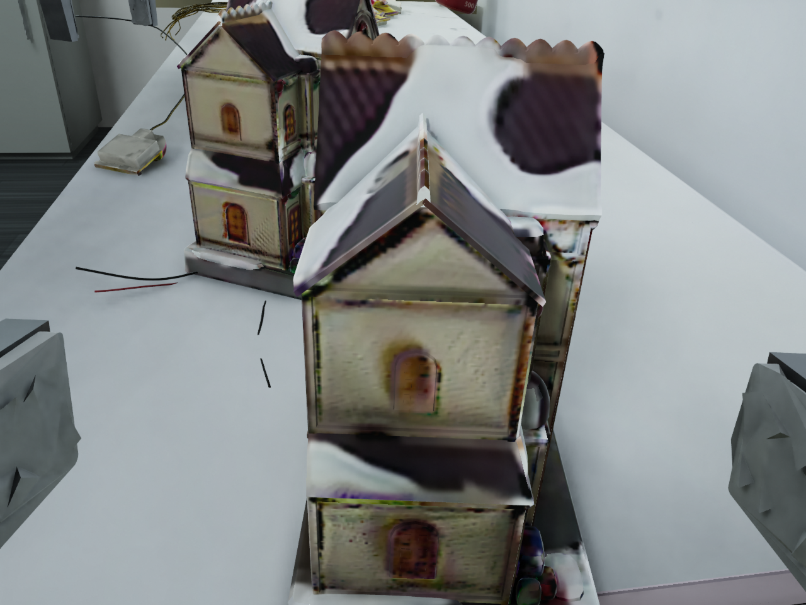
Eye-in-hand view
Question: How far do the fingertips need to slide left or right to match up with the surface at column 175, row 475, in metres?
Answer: left 0.073m

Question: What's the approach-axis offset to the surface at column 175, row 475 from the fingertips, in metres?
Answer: 0.118m

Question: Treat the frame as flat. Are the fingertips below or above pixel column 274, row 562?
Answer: above

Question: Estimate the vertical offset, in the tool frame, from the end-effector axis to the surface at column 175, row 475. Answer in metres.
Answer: down 0.083m

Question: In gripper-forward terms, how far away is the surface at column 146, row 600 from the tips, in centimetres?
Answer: 7.6cm

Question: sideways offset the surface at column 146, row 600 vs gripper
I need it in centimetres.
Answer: left 6.7cm

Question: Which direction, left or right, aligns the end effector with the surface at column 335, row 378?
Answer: left

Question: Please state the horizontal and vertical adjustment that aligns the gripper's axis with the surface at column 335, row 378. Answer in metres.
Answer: left 0.015m; down 0.023m

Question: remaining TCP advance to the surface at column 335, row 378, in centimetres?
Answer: 6.0cm

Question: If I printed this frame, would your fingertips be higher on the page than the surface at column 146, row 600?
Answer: yes

